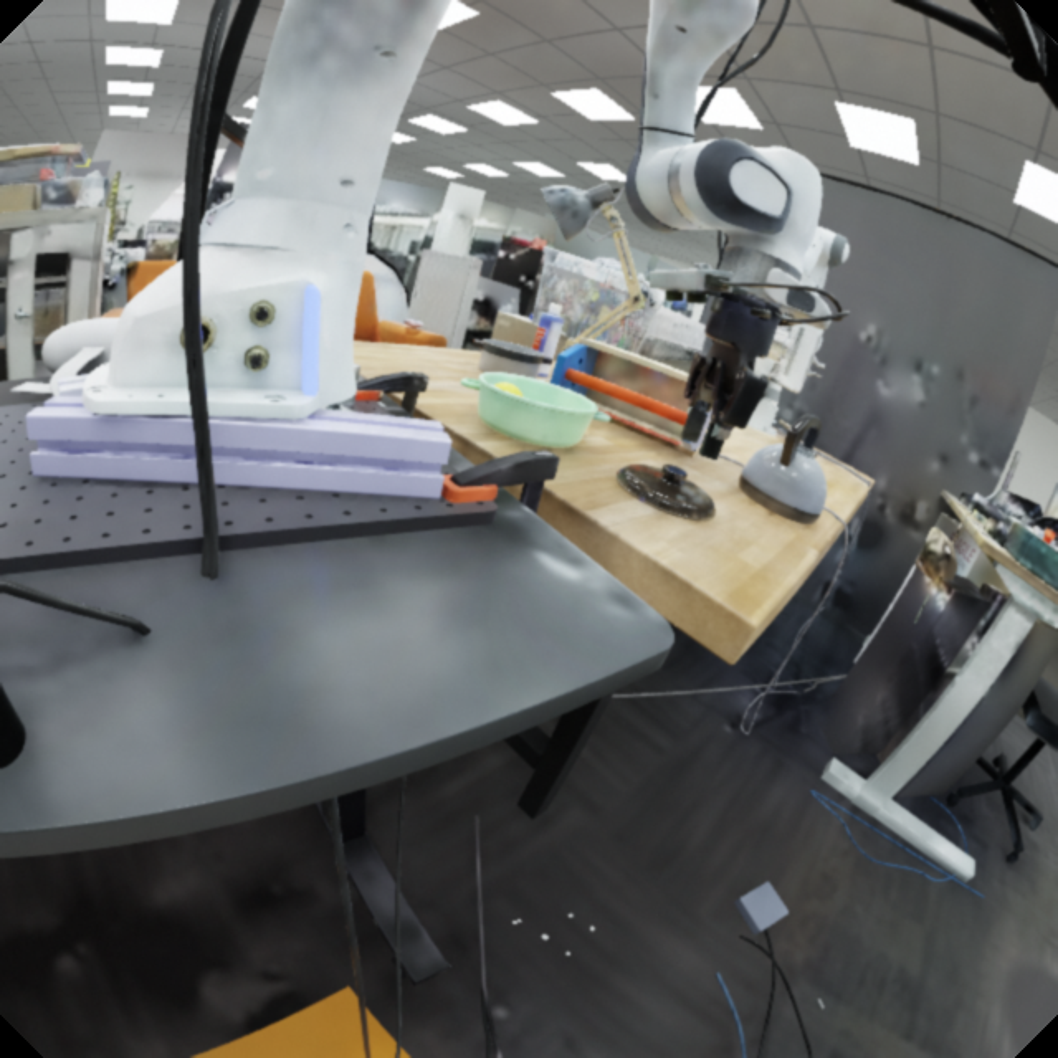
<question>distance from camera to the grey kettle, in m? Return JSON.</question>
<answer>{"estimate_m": 0.609}</answer>
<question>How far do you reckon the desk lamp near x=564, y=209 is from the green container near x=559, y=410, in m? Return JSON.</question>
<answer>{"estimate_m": 0.743}</answer>
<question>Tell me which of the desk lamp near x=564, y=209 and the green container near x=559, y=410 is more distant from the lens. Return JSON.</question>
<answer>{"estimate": "desk lamp"}</answer>
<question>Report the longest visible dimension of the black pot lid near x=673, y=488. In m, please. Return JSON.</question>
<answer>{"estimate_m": 0.118}</answer>
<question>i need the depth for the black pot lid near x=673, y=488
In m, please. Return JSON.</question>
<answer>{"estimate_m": 0.526}</answer>
